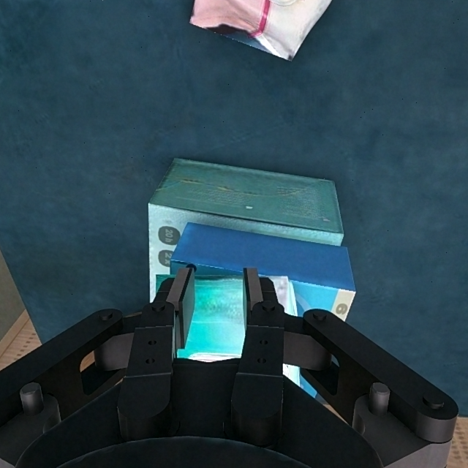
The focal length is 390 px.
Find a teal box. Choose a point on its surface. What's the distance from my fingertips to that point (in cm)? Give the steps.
Where the fingertips would meet: at (218, 291), depth ≈ 18.8 cm
Teal box: at (230, 197), depth ≈ 34.6 cm
Forward = object depth − fingertip depth = 34.6 − 18.8 = 15.8 cm
Right of the fingertips ≈ 0.4 cm
Down from the fingertips ≈ -6.0 cm
Straight-line distance = √(forward² + right² + down²) = √(15.8² + 0.4² + (-6.0)²) = 16.9 cm
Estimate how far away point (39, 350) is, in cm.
12.3
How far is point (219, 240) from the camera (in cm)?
31.0
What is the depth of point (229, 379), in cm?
11.2
